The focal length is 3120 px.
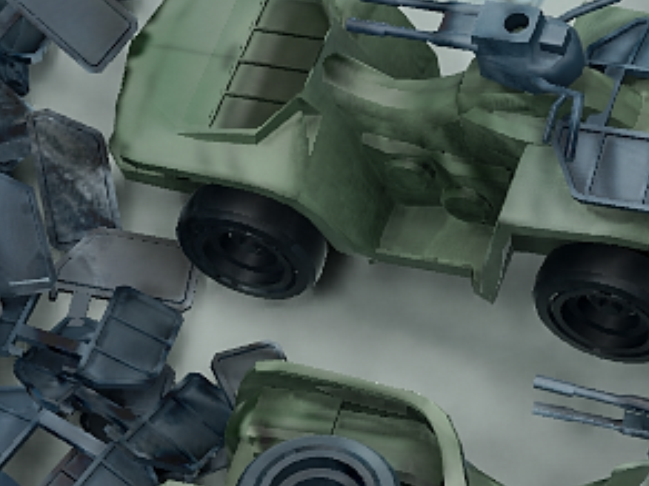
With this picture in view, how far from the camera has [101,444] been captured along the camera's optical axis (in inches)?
35.26

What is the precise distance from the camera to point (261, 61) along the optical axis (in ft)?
2.980

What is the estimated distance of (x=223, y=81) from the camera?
90.5cm

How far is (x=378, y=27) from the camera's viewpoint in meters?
0.859

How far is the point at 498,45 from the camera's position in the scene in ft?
2.775

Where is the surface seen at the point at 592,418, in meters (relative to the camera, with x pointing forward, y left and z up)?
(0.882, -0.075, -0.049)

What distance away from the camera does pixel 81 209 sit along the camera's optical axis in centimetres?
94.8

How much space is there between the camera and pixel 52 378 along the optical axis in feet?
2.985

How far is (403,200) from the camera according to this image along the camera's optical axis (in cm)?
92.0

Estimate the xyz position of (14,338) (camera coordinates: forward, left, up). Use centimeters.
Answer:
(90.7, 9.0, -2.8)

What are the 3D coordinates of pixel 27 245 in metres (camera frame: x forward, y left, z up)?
(0.924, 0.088, -0.001)

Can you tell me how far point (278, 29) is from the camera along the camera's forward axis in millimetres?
912
